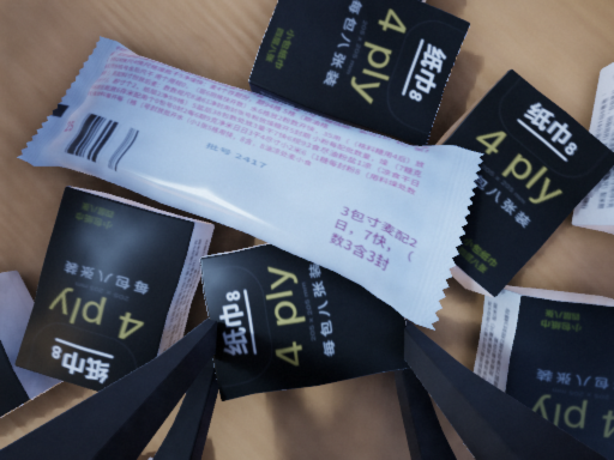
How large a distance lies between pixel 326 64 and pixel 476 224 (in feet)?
0.24

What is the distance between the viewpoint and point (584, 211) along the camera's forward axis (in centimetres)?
11.1

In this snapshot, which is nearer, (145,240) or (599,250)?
(145,240)

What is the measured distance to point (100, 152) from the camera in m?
0.10

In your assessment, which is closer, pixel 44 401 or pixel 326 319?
pixel 326 319

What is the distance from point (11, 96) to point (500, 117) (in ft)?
0.61

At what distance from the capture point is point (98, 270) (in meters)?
0.10

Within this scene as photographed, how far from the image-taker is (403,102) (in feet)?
0.33

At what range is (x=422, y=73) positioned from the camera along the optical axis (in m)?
0.10

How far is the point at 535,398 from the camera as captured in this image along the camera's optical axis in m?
0.10

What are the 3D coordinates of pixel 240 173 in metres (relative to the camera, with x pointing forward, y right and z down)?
(0.092, -0.021, -0.018)

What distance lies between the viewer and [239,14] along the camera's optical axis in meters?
0.12

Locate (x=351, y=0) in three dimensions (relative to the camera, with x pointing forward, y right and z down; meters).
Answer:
(0.099, 0.015, -0.076)

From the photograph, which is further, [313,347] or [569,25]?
[569,25]

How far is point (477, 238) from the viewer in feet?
0.32

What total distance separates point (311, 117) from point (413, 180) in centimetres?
3.8

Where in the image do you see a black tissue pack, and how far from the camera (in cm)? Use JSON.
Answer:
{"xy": [94, 309], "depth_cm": 9.7}

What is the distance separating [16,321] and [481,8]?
215 mm
